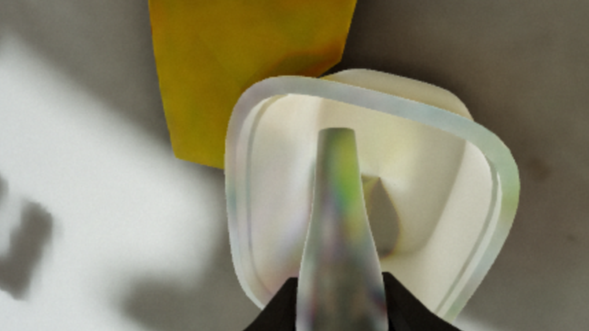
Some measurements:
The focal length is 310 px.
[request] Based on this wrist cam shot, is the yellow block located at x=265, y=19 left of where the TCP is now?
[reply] Yes
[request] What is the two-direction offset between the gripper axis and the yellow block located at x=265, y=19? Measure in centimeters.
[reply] 2.4 cm left, 8.8 cm up.
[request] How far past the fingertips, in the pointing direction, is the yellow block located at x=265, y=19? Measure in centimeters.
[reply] 2.6 cm forward.
